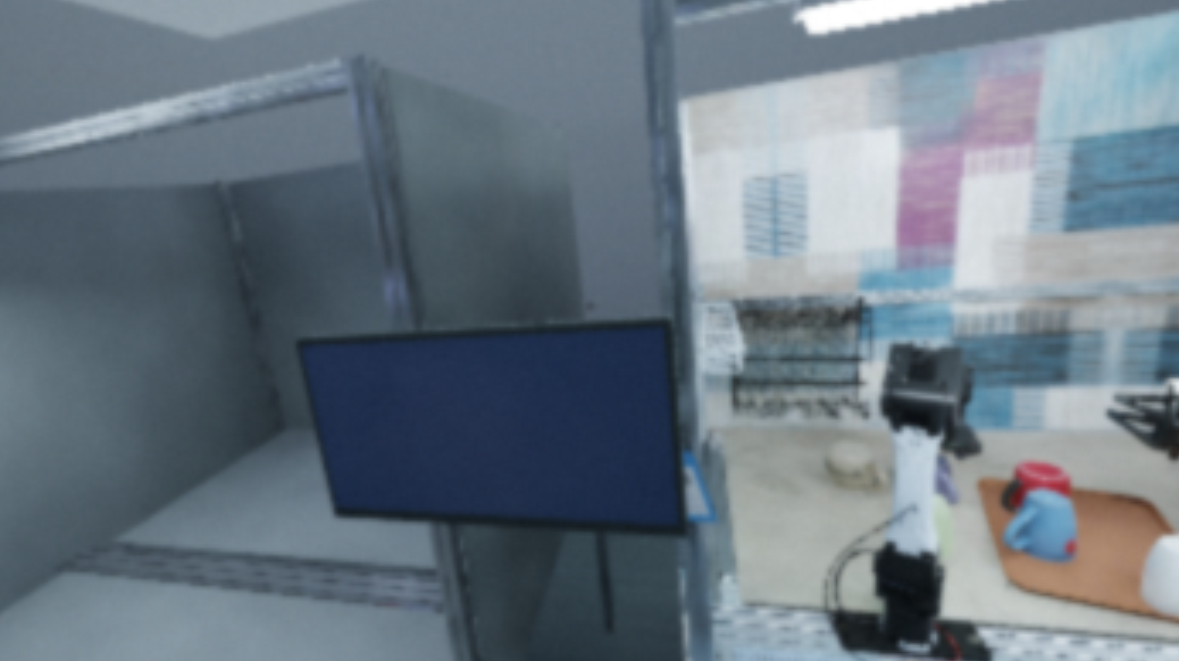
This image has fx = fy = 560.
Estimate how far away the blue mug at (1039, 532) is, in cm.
100.3
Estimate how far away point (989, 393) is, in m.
1.472
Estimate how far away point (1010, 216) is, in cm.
135.5
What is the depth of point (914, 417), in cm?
84.1
